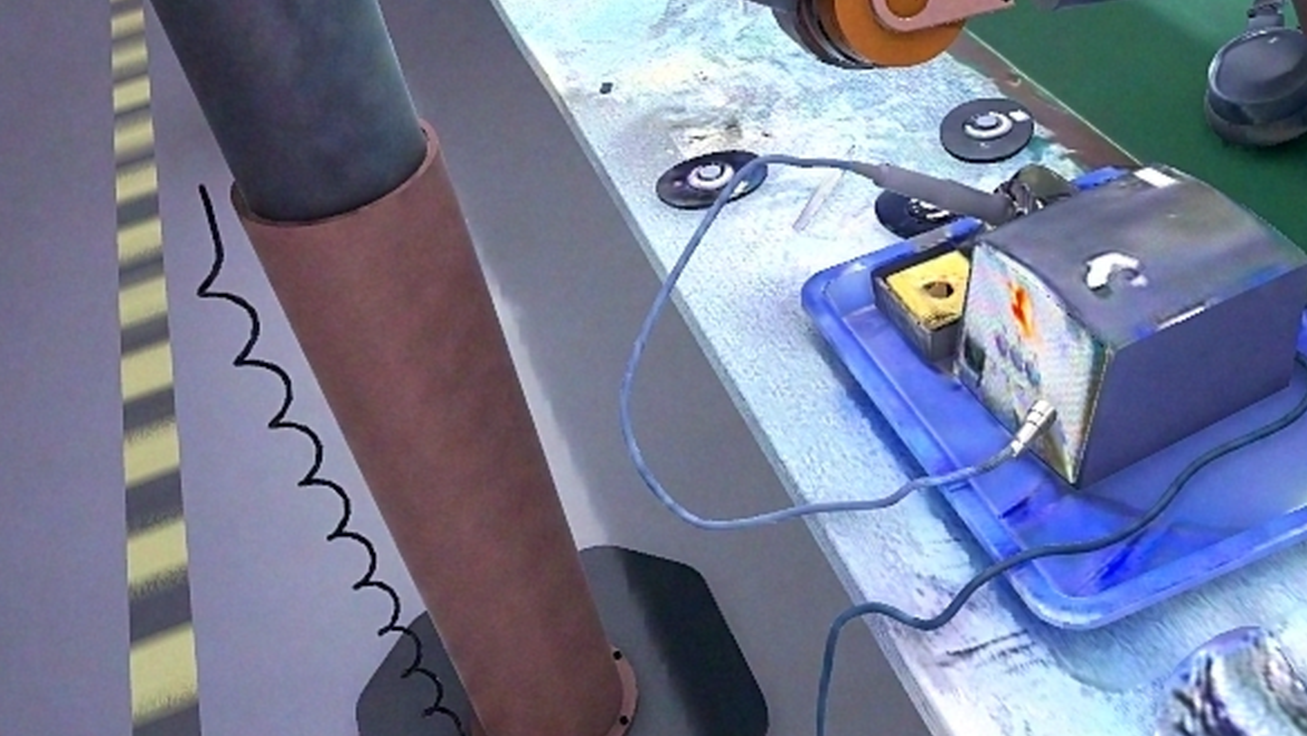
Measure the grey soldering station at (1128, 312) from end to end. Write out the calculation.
Real span ≈ 20.9 cm
Edge pixels: (971, 391), (1284, 235)
Span in pixels = √((1284 − 971)² + (391 − 235)²) = 350 px
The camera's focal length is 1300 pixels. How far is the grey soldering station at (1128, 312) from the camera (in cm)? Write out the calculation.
Distance from the camera = focal length × real span / span in pixels = 1300 × 20.9 / 350 = 77.6 cm
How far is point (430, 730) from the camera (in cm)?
162.1
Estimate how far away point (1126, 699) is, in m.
0.686
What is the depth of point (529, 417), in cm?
129.0
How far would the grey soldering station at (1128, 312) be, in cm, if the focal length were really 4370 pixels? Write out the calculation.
Distance from the camera = focal length × real span / span in pixels = 4370 × 20.9 / 350 = 261.0 cm
